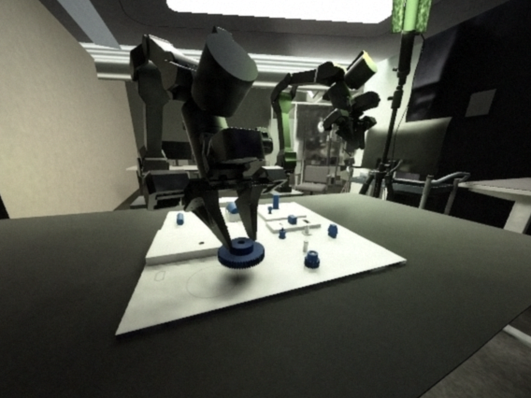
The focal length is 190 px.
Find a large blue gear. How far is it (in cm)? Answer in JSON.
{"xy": [243, 257], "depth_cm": 23.3}
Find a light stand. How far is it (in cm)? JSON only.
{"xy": [418, 0], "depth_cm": 62.1}
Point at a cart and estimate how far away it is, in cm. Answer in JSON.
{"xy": [425, 191], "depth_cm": 117.0}
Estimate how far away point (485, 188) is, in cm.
113.1
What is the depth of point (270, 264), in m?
0.277
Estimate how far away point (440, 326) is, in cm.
19.1
